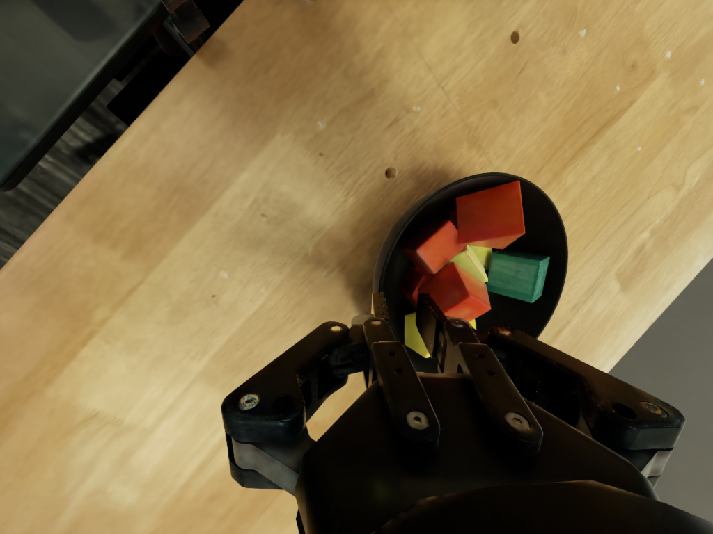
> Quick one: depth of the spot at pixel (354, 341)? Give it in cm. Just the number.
11.8
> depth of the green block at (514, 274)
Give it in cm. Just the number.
23.7
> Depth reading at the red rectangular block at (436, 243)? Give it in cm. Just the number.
21.7
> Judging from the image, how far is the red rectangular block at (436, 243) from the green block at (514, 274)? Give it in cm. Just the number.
8.0
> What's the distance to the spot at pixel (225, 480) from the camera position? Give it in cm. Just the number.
26.8
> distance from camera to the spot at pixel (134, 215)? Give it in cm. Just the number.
19.2
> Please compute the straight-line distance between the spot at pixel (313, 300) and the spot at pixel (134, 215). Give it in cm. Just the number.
14.6
